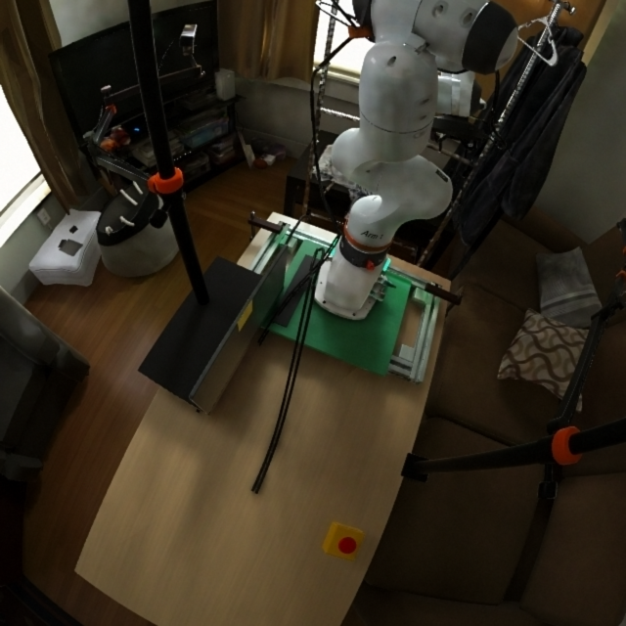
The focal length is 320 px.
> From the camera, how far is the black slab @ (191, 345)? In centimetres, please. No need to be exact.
68
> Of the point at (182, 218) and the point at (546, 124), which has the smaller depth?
point at (182, 218)
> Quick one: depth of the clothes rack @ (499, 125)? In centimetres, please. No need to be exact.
89
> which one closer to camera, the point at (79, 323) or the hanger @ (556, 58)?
hanger @ (556, 58)
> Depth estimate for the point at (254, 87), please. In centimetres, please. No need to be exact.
186
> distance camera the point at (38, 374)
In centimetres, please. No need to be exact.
95
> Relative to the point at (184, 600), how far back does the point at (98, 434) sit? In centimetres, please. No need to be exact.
75
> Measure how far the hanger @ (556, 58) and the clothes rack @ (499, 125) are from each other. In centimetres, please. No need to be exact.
40
